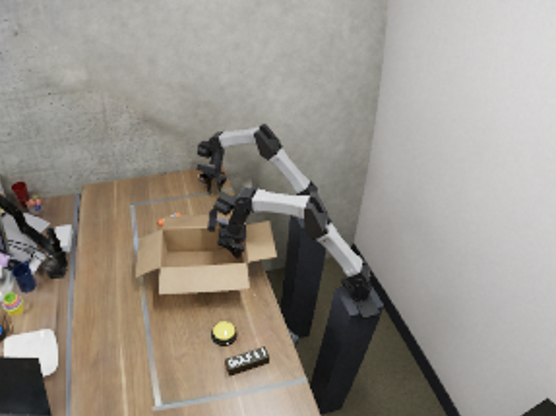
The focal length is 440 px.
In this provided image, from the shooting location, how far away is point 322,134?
2335 millimetres

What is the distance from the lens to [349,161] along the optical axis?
2513 mm

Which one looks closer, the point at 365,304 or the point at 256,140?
the point at 365,304

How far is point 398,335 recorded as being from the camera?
2478 millimetres

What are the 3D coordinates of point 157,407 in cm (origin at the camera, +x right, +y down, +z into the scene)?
(-33.6, 61.2, 118.8)

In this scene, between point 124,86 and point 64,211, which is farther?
point 64,211

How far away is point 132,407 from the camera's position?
46.30 inches

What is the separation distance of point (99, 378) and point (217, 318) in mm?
454

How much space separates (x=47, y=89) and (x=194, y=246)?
975 millimetres

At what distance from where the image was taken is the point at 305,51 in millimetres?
2006

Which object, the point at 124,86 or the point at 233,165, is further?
the point at 233,165

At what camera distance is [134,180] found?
6.880 feet

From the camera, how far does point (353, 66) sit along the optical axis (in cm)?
214.3

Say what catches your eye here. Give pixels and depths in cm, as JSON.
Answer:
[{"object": "black laptop", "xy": [12, 386], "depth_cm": 110.6}, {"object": "golf ball carton", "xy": [254, 358], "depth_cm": 131.1}, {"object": "brown cardboard box", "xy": [169, 248], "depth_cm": 169.0}]

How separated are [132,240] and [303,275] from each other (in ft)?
2.708

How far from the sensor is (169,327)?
4.688 feet

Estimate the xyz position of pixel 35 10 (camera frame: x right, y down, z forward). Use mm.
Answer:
(-994, -820, 1475)

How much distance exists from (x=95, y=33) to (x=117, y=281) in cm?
105.0
